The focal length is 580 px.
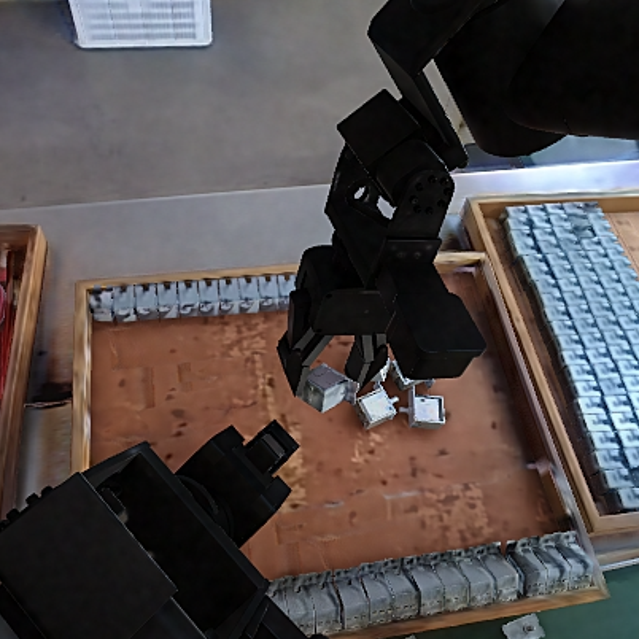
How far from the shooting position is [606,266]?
0.885 metres

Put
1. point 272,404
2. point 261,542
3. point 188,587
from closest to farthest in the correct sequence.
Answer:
point 188,587 < point 261,542 < point 272,404

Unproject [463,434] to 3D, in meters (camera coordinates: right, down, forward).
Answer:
(0.159, 0.128, 0.659)

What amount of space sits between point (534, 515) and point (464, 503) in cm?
7.5

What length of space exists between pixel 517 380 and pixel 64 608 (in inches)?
22.20

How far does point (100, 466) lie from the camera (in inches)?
10.16

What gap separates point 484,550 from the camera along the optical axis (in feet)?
1.888

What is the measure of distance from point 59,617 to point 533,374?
2.195 feet

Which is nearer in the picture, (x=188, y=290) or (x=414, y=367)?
(x=414, y=367)

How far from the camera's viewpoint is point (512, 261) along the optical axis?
2.943 feet

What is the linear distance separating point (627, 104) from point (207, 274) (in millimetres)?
486

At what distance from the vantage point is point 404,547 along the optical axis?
59.3 cm

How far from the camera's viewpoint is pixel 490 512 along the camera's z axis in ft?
2.038

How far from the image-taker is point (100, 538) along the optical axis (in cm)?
22.0

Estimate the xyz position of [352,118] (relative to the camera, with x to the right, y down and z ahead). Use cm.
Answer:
(2.2, -13.8, 39.9)

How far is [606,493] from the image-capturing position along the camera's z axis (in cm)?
73.0

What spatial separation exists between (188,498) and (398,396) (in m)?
0.409

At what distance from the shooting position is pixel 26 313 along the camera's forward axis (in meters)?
0.725

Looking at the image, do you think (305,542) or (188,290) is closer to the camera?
(305,542)

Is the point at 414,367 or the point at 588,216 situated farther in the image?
the point at 588,216

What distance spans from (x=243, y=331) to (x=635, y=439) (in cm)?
50.0

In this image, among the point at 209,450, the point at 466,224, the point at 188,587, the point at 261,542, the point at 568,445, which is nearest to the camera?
the point at 188,587

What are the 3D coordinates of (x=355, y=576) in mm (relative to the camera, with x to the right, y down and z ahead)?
(33, 239, 552)
